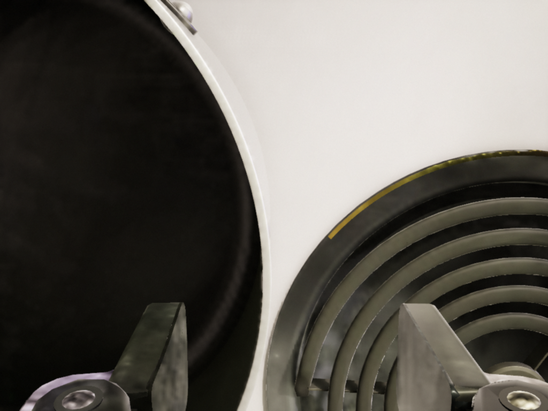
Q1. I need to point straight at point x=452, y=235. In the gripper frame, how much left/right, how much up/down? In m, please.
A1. right: 0.092 metres, down: 0.028 metres

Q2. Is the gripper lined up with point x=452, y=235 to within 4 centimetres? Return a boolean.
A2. false

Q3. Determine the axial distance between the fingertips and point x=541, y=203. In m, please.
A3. approximately 0.158 metres

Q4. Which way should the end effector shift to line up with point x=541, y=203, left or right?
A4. right

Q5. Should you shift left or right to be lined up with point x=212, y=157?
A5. left

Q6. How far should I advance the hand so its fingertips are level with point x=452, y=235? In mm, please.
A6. approximately 206 millimetres

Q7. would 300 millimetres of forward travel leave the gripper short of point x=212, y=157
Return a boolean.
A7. false

